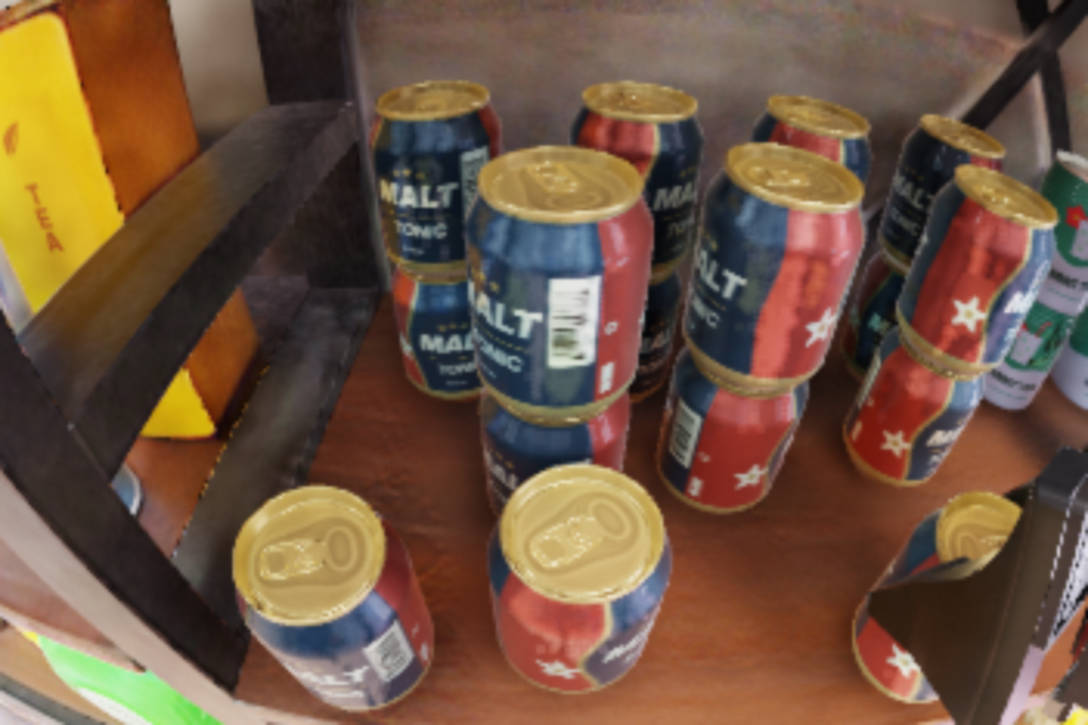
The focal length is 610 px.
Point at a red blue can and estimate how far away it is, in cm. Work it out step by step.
Position in the image: (581, 568)
Edge pixels: (490, 579), (669, 579)
Size in the image = 669 - 490 = 179 px
Physical size: about 5.9 cm
Distance from the camera = focal length * physical size / size in the image = 610 * 5.9 / 179 = 20.1 cm
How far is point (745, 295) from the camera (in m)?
0.210
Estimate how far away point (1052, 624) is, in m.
0.105
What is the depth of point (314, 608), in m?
0.171
